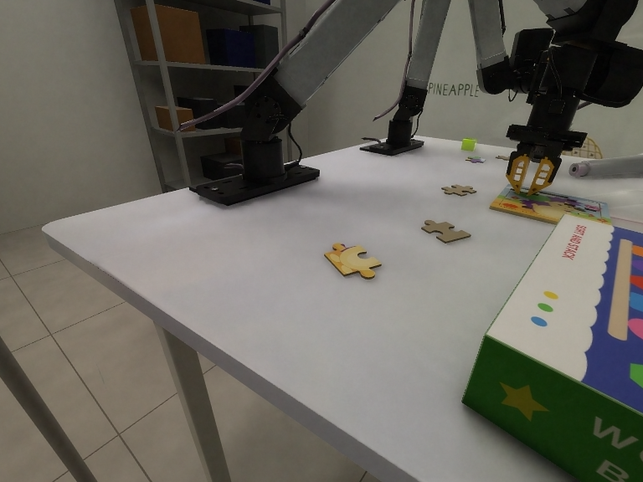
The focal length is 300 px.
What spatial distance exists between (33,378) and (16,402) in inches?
3.28

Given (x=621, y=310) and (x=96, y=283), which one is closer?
(x=621, y=310)

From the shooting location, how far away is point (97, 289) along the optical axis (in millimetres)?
1501

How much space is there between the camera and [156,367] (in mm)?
1103

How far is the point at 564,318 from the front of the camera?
0.484 ft

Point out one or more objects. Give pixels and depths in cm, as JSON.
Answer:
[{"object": "silver tapered cylinder", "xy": [630, 166], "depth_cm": 58.8}]

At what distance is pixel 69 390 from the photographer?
104.0 centimetres

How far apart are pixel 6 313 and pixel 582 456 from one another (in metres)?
1.87

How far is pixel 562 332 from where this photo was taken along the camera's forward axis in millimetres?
139

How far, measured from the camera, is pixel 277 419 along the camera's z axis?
3.014ft

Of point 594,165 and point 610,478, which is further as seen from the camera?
point 594,165

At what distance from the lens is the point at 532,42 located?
1.998ft

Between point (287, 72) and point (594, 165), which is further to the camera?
point (594, 165)

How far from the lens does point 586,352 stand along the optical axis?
12.8cm

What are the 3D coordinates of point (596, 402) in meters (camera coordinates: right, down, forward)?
(0.113, 0.066, 0.112)

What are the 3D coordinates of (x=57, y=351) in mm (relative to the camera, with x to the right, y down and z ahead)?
(-922, 390, 1185)

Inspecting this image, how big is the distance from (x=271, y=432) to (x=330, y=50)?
0.95 meters

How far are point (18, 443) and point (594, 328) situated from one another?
1.30 meters
